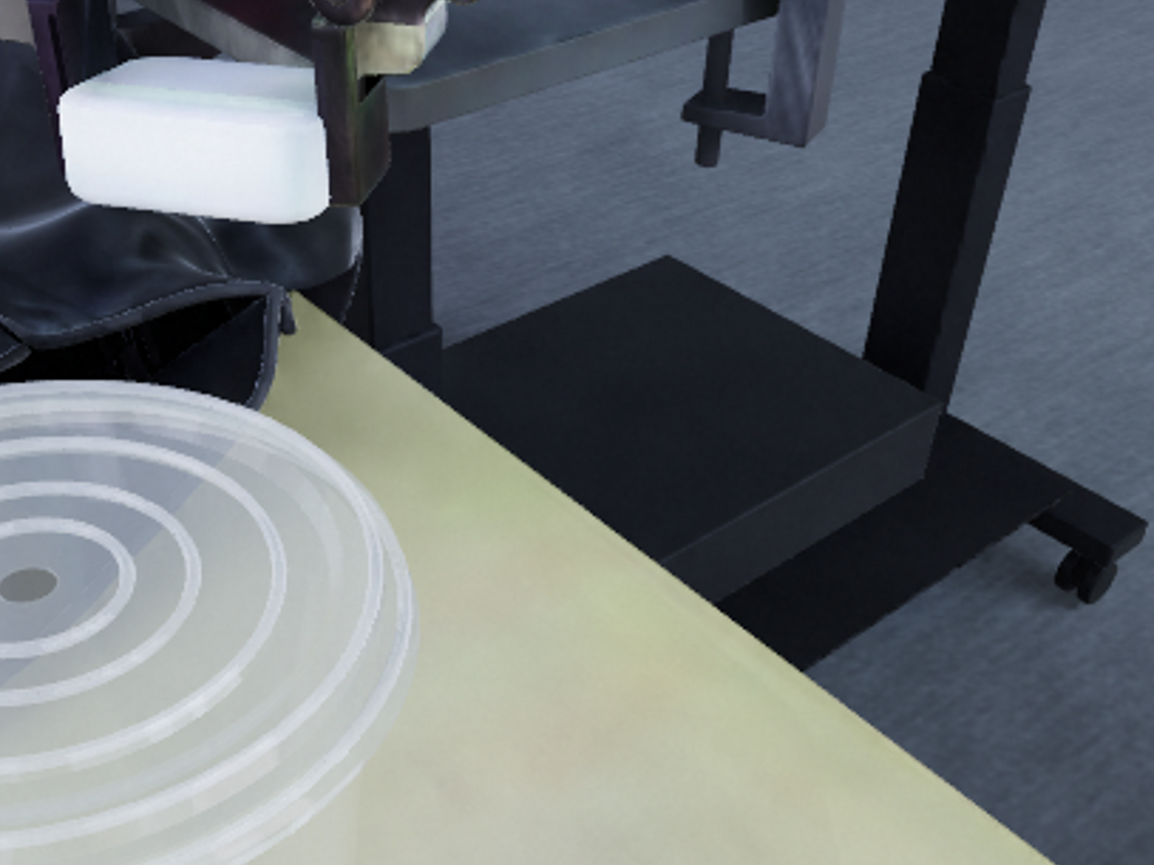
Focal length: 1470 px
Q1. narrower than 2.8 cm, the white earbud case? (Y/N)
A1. N

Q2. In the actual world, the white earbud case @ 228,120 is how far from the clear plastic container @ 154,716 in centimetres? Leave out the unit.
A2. 14.6

